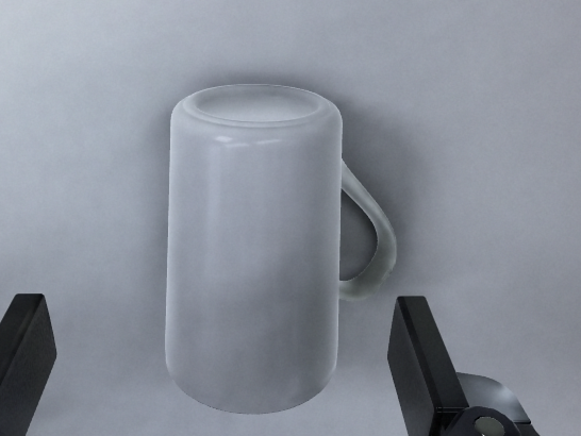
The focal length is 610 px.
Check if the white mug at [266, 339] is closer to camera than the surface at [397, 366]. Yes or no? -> no
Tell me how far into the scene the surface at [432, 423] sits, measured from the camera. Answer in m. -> 0.121 m
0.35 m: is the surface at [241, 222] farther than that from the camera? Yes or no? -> no
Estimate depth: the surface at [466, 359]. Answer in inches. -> 14.4 in
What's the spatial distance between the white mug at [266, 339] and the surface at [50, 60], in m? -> 0.157 m
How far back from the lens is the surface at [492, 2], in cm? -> 26.4 cm
